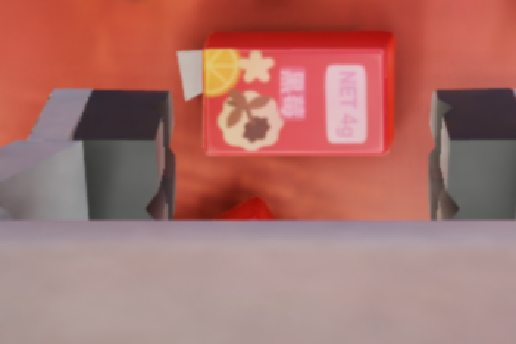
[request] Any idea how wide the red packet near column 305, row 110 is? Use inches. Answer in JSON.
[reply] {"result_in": 0.7}
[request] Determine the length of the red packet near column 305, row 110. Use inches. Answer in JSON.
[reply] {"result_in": 1.1}
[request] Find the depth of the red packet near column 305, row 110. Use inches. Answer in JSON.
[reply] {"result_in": 5.8}
